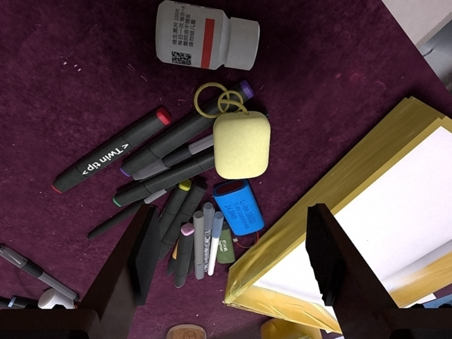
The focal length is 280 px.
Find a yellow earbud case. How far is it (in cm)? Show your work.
Pixel: (233, 151)
Endpoints: (222, 85), (253, 177)
Size in pixels = sqrt((253 - 222)^2 + (177 - 85)^2) = 97 px
Actual size ≈ 8.0 cm
Depth = focal length * actual size / size in pixels = 280 * 8.0 / 97 = 23.1 cm
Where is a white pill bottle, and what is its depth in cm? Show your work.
Pixel: (204, 40)
Endpoints: (155, 29), (229, 40)
Size in pixels = sqrt((229 - 155)^2 + (40 - 29)^2) = 75 px
Actual size ≈ 4.5 cm
Depth = focal length * actual size / size in pixels = 280 * 4.5 / 75 = 16.8 cm
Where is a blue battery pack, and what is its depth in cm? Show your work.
Pixel: (241, 194)
Endpoints: (226, 219), (258, 206)
Size in pixels = sqrt((258 - 226)^2 + (219 - 206)^2) = 35 px
Actual size ≈ 3.7 cm
Depth = focal length * actual size / size in pixels = 280 * 3.7 / 35 = 29.6 cm
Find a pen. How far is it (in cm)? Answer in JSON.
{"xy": [198, 145], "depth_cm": 24.7}
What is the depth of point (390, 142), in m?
0.227
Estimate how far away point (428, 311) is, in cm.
7.6
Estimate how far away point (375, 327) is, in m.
0.080
